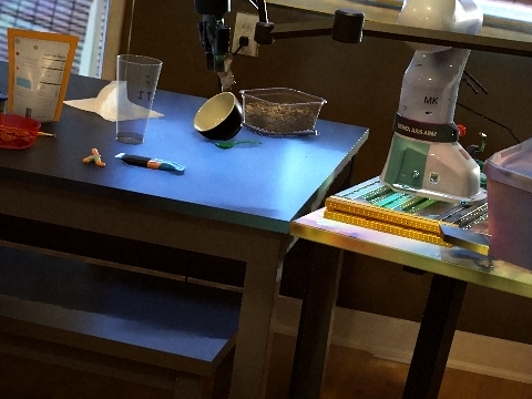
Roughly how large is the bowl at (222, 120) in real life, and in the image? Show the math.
Real size ≈ 10.5 cm
Endpoints: (203, 136), (238, 101)
Size in the image = √((238 - 203)² + (136 - 101)²) = 49 px
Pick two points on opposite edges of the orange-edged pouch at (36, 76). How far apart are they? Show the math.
Real size ≈ 12.4 cm
Endpoints: (9, 73), (68, 80)
Size in the image = √((68 - 9)² + (80 - 73)²) = 59 px
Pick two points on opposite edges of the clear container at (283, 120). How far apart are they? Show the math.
Real size ≈ 17.1 cm
Endpoints: (243, 110), (318, 110)
Size in the image = 318 - 243 = 75 px
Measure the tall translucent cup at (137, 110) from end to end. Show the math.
Real size ≈ 18.9 cm
Endpoints: (137, 144), (139, 55)
Size in the image = √((139 - 137)² + (144 - 55)²) = 89 px
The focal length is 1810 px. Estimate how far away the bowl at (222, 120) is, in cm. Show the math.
Distance from the camera = focal length · real size / size in the image = 1810 · 10.5 / 49 = 387.9 cm
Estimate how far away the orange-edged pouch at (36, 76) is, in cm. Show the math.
Distance from the camera = focal length · real size / size in the image = 1810 · 12.4 / 59 = 380.4 cm
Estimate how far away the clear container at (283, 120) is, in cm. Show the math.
Distance from the camera = focal length · real size / size in the image = 1810 · 17.1 / 75 = 412.7 cm
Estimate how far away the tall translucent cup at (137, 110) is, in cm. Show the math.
Distance from the camera = focal length · real size / size in the image = 1810 · 18.9 / 89 = 384.4 cm
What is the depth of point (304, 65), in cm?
488.8
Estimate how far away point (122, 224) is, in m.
3.452
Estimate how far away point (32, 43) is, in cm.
378.6
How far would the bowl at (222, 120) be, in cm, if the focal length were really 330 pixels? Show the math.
Distance from the camera = focal length · real size / size in the image = 330 · 10.5 / 49 = 70.7 cm
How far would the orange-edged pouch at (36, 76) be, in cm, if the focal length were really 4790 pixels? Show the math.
Distance from the camera = focal length · real size / size in the image = 4790 · 12.4 / 59 = 1006.7 cm
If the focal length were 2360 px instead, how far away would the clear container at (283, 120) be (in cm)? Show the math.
Distance from the camera = focal length · real size / size in the image = 2360 · 17.1 / 75 = 538.1 cm
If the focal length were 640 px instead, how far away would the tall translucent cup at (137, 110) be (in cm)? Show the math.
Distance from the camera = focal length · real size / size in the image = 640 · 18.9 / 89 = 135.9 cm
